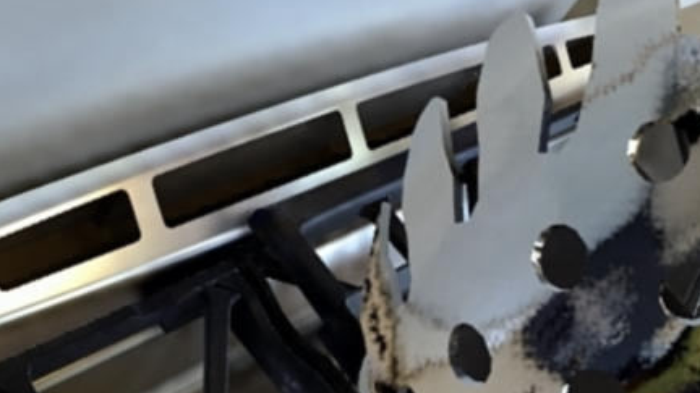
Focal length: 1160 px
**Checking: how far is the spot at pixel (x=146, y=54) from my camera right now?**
Approx. 566 millimetres.

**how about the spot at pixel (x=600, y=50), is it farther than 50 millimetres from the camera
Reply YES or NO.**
YES.

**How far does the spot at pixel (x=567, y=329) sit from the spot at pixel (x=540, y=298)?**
Approx. 4 millimetres.

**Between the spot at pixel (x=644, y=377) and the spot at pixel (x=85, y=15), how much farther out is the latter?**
Approx. 391 millimetres.

